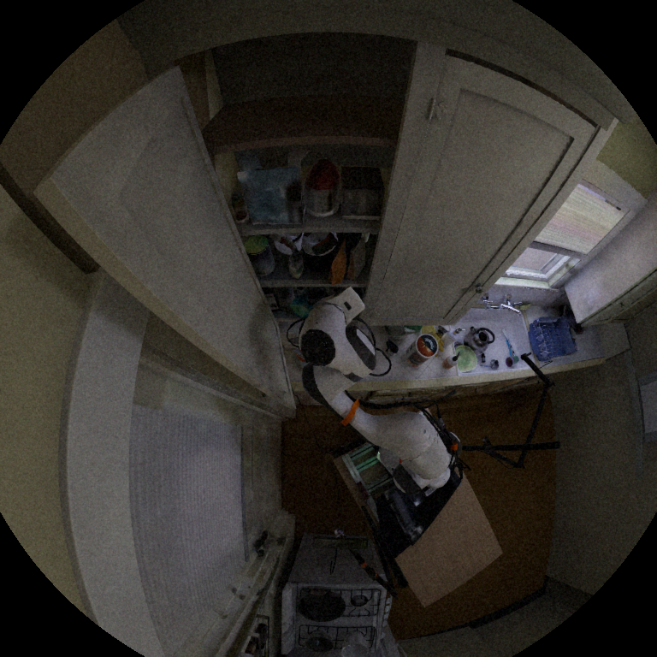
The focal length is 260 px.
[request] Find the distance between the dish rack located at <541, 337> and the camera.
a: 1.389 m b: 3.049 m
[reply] a: 1.389 m
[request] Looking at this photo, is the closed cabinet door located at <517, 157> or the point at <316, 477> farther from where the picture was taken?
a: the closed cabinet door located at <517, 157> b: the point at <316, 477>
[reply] b: the point at <316, 477>
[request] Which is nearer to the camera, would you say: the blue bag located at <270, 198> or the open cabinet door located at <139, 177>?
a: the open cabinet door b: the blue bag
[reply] a: the open cabinet door
